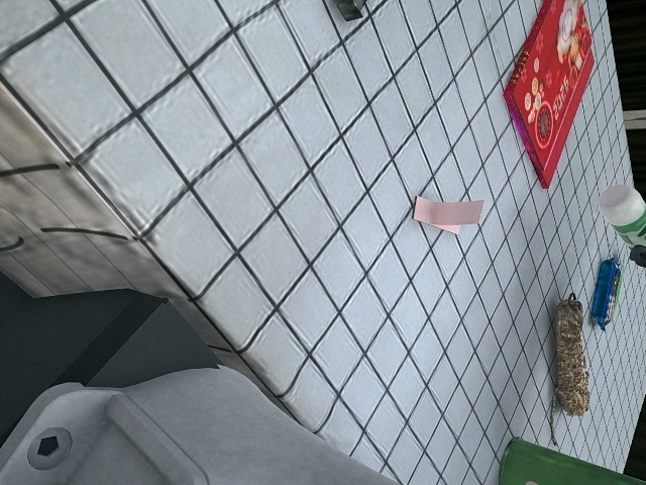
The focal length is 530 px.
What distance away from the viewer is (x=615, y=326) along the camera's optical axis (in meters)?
0.905

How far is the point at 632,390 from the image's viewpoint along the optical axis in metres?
1.038

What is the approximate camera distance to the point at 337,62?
1.129 ft

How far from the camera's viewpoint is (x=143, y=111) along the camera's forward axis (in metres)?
0.248

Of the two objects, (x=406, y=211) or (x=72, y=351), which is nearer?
(x=72, y=351)

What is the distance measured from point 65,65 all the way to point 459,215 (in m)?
0.296

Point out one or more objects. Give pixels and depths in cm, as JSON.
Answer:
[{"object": "pink paper strip", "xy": [434, 216], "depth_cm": 43.5}, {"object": "blue snack packet", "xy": [604, 298], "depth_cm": 78.4}, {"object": "red calendar", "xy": [548, 82], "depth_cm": 57.7}]

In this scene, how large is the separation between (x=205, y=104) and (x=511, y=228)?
0.394 meters

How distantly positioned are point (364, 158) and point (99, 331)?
20.6 centimetres

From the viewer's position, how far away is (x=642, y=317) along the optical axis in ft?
3.438

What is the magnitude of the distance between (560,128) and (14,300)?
0.581m

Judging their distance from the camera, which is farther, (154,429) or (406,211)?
(406,211)

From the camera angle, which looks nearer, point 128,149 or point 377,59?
point 128,149

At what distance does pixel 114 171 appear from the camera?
0.787 feet

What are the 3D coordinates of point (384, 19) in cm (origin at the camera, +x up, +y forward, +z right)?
(15.7, 37.6, 4.3)

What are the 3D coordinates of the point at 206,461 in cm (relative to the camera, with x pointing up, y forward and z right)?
(-7.6, 18.3, -4.1)

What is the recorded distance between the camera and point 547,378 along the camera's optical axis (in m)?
0.685

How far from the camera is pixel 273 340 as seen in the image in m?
0.323
